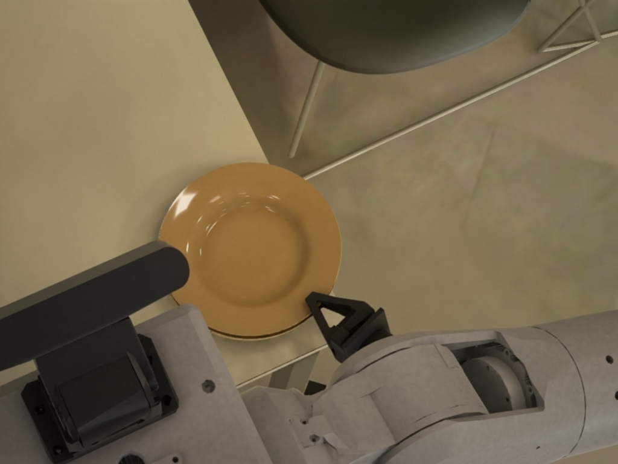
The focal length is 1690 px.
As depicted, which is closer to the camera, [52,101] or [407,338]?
[407,338]

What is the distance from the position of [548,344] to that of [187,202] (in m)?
0.804

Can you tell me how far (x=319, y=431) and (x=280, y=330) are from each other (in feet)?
2.542

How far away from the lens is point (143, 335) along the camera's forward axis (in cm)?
121.4

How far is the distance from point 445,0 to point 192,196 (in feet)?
2.005

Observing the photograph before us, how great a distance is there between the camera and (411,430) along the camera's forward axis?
1.278 meters

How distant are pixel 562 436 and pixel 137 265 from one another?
1.370 ft

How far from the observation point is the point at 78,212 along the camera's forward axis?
2.122m

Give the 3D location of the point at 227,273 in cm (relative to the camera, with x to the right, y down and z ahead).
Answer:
(-10.0, 5.2, 208.8)

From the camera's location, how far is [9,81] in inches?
85.16

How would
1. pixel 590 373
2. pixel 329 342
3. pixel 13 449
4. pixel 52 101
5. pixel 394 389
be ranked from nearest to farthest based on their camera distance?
pixel 13 449, pixel 394 389, pixel 590 373, pixel 329 342, pixel 52 101

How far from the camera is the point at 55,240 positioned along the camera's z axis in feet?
6.920

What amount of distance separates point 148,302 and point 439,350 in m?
0.286

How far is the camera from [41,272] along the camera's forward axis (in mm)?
2096

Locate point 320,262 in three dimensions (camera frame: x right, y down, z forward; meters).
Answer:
(0.014, 0.037, 2.077)

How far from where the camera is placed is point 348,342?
1.961 m

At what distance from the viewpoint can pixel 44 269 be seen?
2.098 m

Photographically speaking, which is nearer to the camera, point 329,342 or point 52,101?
point 329,342

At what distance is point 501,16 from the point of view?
2514 mm

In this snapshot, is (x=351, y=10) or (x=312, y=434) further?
(x=351, y=10)

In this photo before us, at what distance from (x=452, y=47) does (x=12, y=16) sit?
670mm

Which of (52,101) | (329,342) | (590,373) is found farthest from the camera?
(52,101)

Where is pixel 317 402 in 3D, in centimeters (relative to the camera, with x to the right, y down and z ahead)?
(0.6, 13.0, 129.2)
